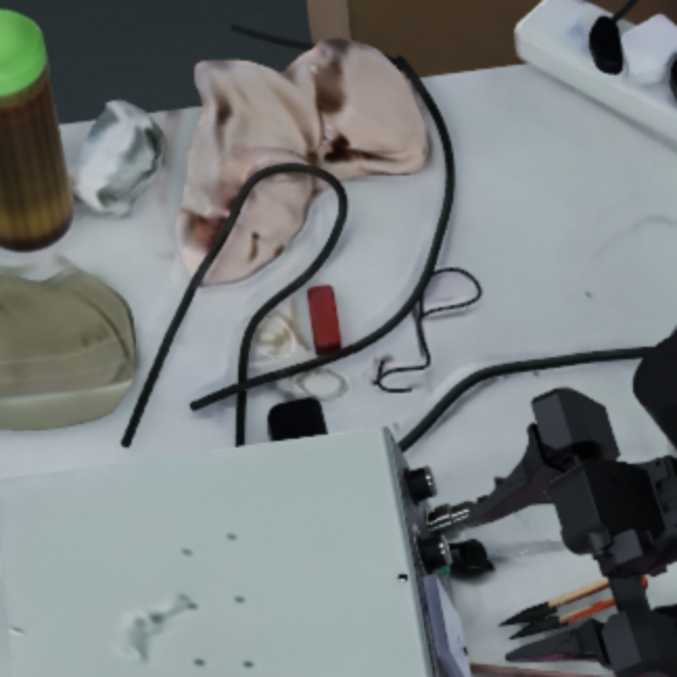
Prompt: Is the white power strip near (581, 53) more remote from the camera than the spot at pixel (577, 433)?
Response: Yes.

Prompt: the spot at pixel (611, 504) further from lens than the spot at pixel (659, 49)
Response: No.

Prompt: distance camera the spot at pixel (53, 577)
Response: 2.06 m.

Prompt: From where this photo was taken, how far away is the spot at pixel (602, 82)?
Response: 2.48 m.

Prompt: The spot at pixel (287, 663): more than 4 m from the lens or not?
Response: No.

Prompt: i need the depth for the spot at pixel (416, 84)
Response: 2.51 m.

